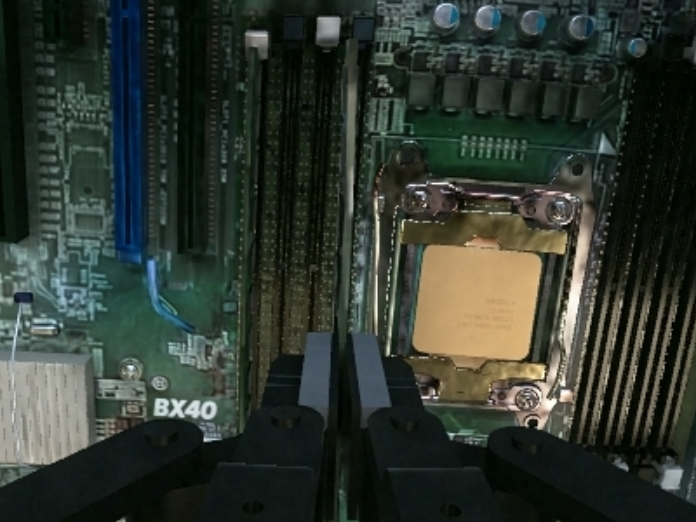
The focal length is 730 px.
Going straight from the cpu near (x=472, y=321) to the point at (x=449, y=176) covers 5 cm.
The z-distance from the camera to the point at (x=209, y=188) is 25 cm.
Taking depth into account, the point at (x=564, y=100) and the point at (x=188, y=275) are 14 cm apart.
